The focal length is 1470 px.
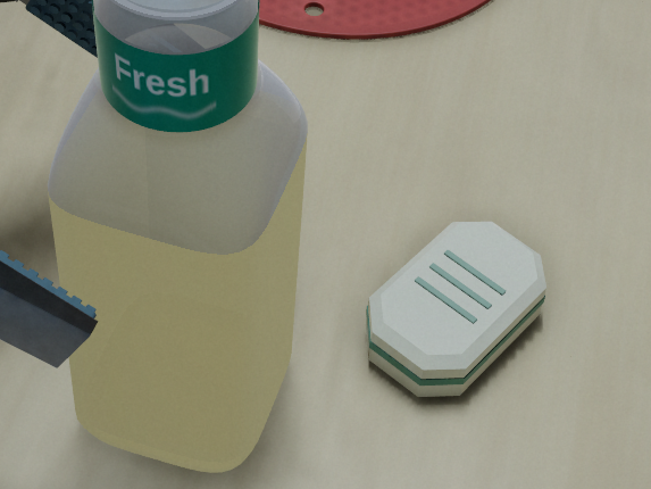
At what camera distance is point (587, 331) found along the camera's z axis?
517 mm

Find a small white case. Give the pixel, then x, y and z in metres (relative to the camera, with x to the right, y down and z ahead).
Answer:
(440,309), at (0.038, 0.022, 0.492)

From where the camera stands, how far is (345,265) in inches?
20.87

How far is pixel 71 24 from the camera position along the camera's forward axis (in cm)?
44.1

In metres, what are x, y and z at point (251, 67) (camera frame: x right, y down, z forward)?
(-0.018, -0.044, 0.366)

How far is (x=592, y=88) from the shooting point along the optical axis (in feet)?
1.945

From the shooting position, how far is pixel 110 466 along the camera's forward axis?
1.563 ft

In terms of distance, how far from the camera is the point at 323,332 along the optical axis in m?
0.512

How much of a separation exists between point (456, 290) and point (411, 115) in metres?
0.105

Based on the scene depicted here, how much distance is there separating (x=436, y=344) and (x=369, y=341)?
24 mm

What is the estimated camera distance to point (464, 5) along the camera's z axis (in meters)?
0.614

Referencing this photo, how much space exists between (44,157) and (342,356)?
138 mm

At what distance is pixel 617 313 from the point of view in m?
0.523

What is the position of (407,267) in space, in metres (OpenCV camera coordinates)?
(0.028, 0.008, 0.504)

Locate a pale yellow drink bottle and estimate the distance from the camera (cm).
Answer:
[225, 144], 37.2 cm
